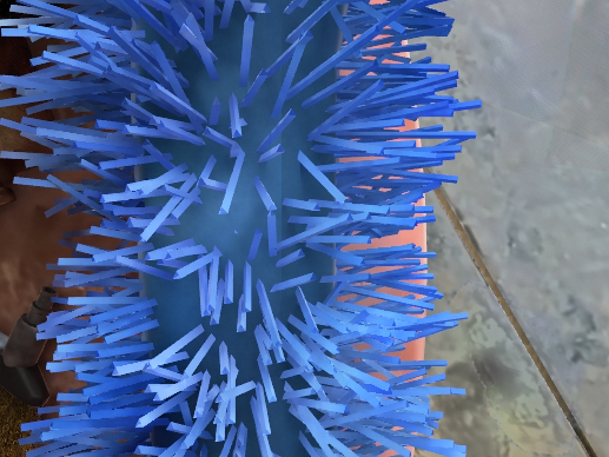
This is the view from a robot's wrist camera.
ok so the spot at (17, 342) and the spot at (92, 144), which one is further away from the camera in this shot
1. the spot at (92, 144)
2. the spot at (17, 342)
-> 2
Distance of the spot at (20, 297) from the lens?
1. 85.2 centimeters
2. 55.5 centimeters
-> 2
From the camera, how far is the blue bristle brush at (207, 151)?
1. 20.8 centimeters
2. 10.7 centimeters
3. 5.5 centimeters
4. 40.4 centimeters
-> 3
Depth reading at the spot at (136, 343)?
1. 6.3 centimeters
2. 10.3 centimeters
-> 1
